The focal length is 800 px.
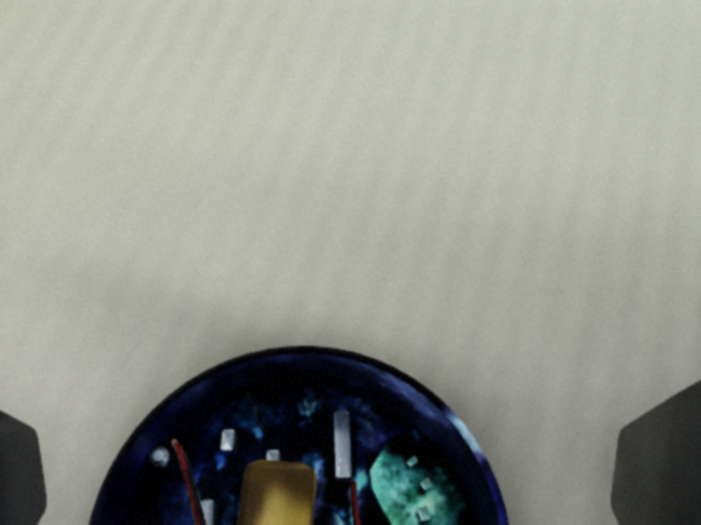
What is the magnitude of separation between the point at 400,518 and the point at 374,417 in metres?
0.016

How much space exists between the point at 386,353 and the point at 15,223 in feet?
0.234

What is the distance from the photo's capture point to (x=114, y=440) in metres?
0.129

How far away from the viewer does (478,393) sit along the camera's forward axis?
132 millimetres

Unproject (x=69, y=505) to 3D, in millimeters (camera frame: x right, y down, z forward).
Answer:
(-44, 38, 124)

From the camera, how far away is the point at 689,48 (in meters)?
0.164

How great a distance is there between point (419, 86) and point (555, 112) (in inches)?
1.06

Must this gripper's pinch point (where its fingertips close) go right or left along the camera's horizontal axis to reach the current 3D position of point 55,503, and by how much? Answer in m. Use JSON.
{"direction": "left", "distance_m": 0.043}

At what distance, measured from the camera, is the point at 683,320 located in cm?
13.8

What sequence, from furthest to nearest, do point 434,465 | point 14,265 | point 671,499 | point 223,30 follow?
point 223,30, point 14,265, point 434,465, point 671,499

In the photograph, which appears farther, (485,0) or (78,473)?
(485,0)

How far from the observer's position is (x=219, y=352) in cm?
13.5

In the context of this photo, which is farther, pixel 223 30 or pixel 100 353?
pixel 223 30

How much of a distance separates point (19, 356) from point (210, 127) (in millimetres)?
55

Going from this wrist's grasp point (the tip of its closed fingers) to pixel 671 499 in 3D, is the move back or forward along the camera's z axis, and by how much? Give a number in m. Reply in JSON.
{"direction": "back", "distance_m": 0.018}

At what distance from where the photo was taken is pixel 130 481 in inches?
4.52

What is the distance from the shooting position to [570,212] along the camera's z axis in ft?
0.483

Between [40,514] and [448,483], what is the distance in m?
0.055

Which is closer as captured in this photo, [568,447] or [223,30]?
[568,447]

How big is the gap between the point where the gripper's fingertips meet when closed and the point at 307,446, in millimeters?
20

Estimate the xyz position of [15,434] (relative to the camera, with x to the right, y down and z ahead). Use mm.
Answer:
(-39, 20, 94)

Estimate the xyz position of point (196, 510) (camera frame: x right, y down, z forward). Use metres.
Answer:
(-0.020, 0.032, 0.104)

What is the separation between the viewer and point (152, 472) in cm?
11.6

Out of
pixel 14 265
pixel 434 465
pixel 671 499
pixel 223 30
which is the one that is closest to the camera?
pixel 671 499

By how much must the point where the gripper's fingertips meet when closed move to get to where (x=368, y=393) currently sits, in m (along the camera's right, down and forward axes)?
(0.006, -0.005, 0.022)

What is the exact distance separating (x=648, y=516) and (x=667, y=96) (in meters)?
0.096

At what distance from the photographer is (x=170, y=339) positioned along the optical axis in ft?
0.447
